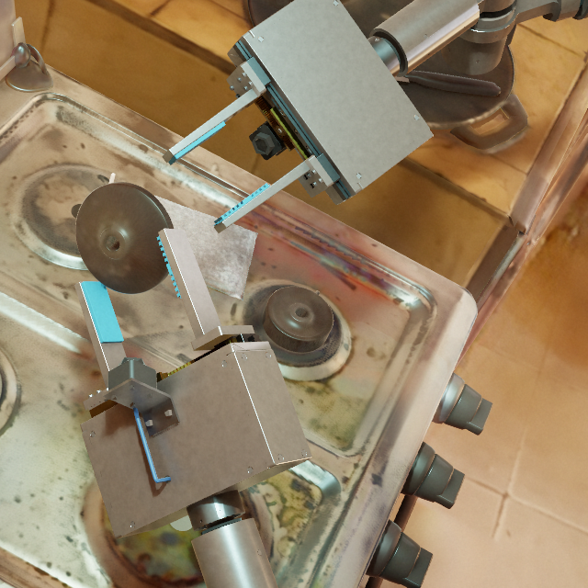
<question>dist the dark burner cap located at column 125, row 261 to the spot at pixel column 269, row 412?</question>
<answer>6.2 inches</answer>
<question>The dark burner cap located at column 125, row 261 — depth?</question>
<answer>32.8 inches</answer>
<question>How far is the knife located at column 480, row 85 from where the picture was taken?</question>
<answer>52.6 inches</answer>
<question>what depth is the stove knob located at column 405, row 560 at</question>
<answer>40.1 inches</answer>
